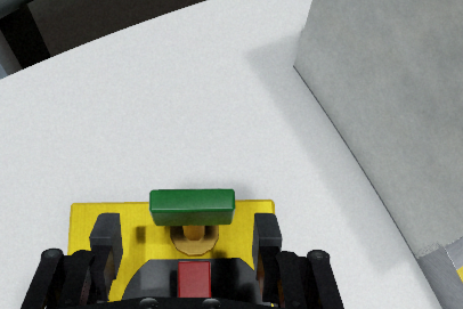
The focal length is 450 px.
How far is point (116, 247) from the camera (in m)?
0.158
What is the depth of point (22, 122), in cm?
28.5
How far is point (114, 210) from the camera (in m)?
0.230
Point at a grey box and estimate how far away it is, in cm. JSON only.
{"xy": [420, 6], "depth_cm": 16.1}
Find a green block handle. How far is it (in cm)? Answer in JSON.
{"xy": [194, 232], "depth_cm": 20.3}
